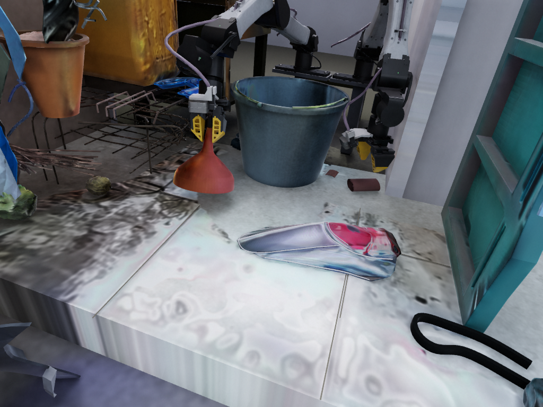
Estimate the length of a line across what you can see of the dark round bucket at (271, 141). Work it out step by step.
Actual size ≈ 27.3 cm
Edge pixels: (238, 131), (335, 131)
Size in the image = 335 - 238 = 97 px
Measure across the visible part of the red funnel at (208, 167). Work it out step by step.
Actual size ≈ 12.4 cm
Edge pixels: (193, 156), (234, 186)
Size in the image = √((234 - 193)² + (186 - 156)²) = 51 px
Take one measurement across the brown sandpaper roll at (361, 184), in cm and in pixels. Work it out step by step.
Actual size ≈ 9.5 cm
Edge pixels: (347, 185), (379, 184)
Size in the image = √((379 - 347)² + (185 - 184)²) = 32 px
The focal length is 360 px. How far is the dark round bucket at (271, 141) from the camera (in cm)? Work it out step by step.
Distance from the camera = focal length · actual size / size in the image = 360 · 27.3 / 97 = 101.3 cm
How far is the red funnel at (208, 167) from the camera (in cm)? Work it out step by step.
Distance from the camera = focal length · actual size / size in the image = 360 · 12.4 / 51 = 87.5 cm
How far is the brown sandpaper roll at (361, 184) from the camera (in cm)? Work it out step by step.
Distance from the camera = focal length · actual size / size in the image = 360 · 9.5 / 32 = 106.9 cm
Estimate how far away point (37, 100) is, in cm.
84.7
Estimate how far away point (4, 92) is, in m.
0.945
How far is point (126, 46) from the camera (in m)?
0.985
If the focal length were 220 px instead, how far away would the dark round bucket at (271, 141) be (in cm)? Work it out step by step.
Distance from the camera = focal length · actual size / size in the image = 220 · 27.3 / 97 = 61.9 cm
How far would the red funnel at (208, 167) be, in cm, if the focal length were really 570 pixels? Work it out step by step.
Distance from the camera = focal length · actual size / size in the image = 570 · 12.4 / 51 = 138.6 cm
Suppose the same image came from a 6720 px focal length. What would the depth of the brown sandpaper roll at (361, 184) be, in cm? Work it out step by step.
Distance from the camera = focal length · actual size / size in the image = 6720 · 9.5 / 32 = 1995.0 cm
